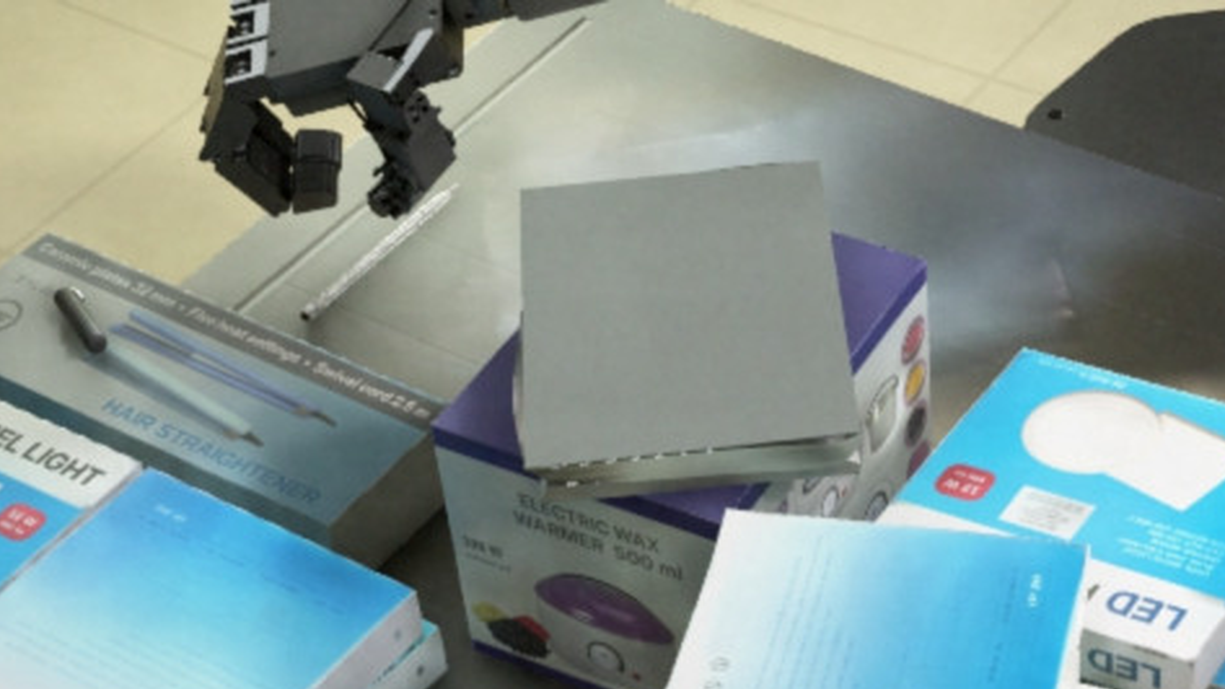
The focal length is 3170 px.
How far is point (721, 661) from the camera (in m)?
1.354
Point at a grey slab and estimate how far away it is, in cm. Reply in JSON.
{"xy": [682, 301], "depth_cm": 153.3}
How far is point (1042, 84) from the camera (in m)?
3.101
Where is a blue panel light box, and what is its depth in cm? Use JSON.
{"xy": [249, 666], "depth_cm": 153.3}
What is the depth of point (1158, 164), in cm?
233.8
